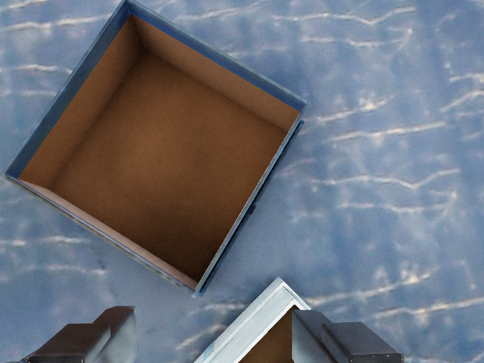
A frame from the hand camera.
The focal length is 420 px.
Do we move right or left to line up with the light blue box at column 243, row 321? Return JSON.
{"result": "right"}
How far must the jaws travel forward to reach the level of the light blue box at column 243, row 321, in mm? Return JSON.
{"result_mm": 170}
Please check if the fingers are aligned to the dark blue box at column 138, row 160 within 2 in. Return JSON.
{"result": false}
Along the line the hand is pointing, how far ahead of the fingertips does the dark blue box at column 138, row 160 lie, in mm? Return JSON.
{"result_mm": 189}
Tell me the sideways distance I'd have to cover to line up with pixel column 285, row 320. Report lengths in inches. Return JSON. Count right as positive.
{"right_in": 2.1}
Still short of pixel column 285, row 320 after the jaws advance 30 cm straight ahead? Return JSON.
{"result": false}
